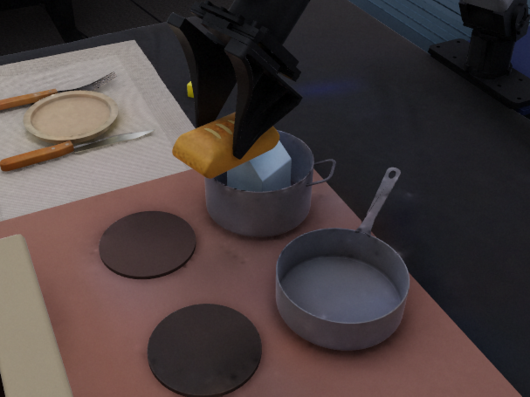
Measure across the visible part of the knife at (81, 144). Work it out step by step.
Actual size ≈ 17.4 cm
Edges: (0, 165), (130, 132)
Size in pixels = sqrt((130 - 0)^2 + (165 - 132)^2) = 134 px
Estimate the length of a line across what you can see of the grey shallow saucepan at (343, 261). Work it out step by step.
Actual size ≈ 11.3 cm
Edges: (276, 267), (400, 256)
Size in pixels = sqrt((400 - 276)^2 + (267 - 256)^2) = 124 px
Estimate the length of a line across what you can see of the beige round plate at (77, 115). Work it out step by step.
Actual size ≈ 12.9 cm
Edges: (23, 117), (116, 117)
Size in pixels = 116 - 23 = 93 px
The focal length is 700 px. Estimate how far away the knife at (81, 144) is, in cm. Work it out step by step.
Depth = focal length * actual size / size in pixels = 700 * 17.4 / 134 = 90.9 cm
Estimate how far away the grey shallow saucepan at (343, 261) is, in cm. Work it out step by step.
Depth = focal length * actual size / size in pixels = 700 * 11.3 / 124 = 63.8 cm
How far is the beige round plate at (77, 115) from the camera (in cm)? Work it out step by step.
Depth = focal length * actual size / size in pixels = 700 * 12.9 / 93 = 97.1 cm
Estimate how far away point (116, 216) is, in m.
0.747
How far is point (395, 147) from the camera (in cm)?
91.7
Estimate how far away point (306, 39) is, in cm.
118.6
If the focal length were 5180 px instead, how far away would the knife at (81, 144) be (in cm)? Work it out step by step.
Depth = focal length * actual size / size in pixels = 5180 * 17.4 / 134 = 672.6 cm
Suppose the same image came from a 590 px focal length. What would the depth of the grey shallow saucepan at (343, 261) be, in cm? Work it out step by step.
Depth = focal length * actual size / size in pixels = 590 * 11.3 / 124 = 53.8 cm
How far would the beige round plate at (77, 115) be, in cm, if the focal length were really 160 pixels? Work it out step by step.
Depth = focal length * actual size / size in pixels = 160 * 12.9 / 93 = 22.2 cm
